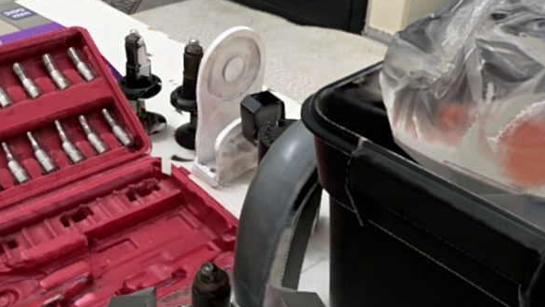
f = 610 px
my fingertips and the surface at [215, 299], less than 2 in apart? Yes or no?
yes
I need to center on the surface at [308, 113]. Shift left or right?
I'm going with right.
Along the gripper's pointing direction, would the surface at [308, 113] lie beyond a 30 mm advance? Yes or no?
no
